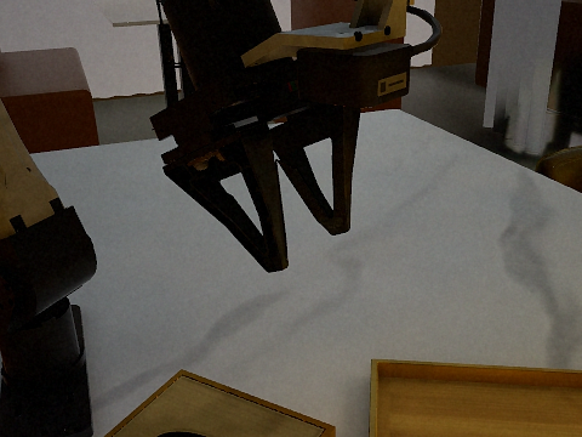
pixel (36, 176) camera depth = 50 cm.
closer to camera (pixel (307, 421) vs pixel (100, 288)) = Pixel (307, 421).
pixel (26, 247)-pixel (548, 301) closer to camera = Pixel (26, 247).
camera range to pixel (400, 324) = 62 cm.
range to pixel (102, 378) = 56 cm.
